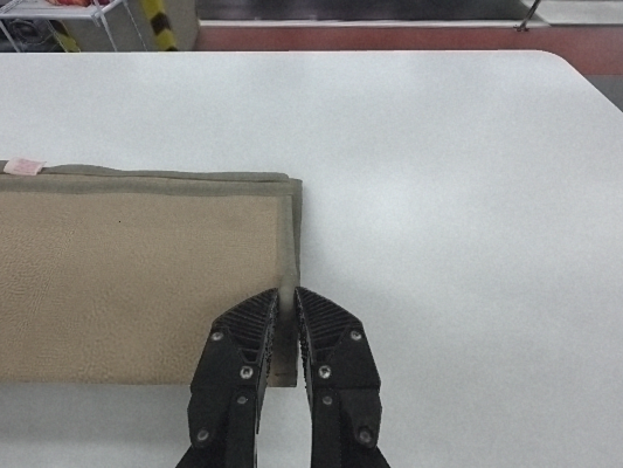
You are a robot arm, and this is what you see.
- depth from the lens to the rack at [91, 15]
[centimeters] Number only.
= 126
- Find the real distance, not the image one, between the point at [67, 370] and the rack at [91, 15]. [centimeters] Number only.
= 186
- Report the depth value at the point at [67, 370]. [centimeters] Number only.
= 15
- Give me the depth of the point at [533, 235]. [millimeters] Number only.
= 284
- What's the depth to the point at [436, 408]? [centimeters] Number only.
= 20
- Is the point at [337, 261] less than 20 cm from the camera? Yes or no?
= no
